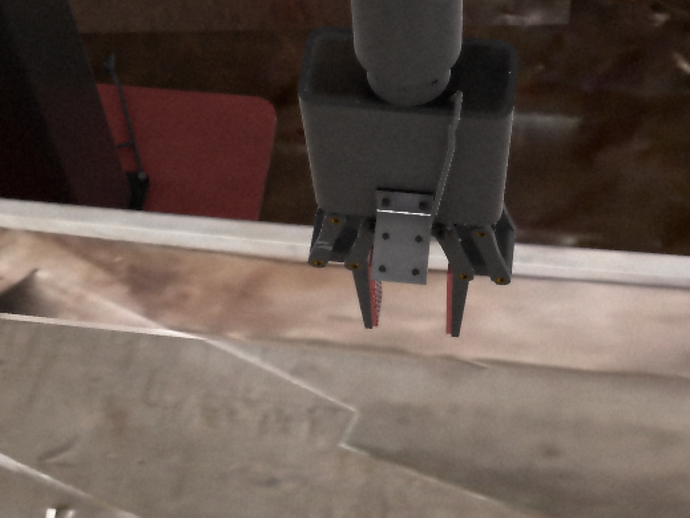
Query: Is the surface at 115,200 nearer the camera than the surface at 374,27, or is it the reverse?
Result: Closer: the surface at 374,27
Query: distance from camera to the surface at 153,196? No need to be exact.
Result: The depth is 186 cm.
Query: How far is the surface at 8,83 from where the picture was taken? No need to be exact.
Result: It's about 142 cm away.
